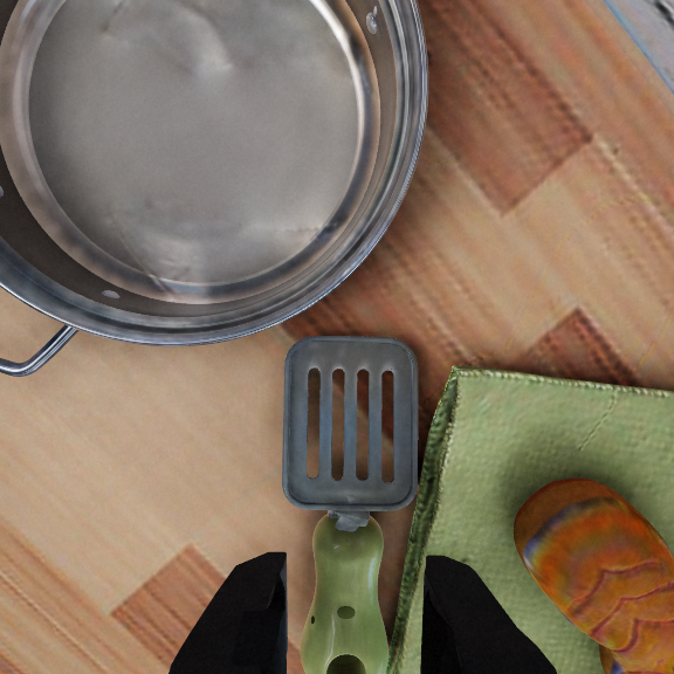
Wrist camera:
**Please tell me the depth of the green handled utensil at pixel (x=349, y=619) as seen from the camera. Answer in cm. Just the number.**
14.1

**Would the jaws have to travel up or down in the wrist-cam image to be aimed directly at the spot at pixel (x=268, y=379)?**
up

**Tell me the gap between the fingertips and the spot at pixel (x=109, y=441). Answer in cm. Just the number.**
7.6

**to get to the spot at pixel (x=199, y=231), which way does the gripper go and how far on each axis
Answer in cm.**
left: 3.8; up: 8.6; forward: 2.8

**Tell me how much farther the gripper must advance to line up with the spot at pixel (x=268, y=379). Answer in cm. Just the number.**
2.9

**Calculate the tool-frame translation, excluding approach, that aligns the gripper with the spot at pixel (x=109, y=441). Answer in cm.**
left: 6.4; up: 3.1

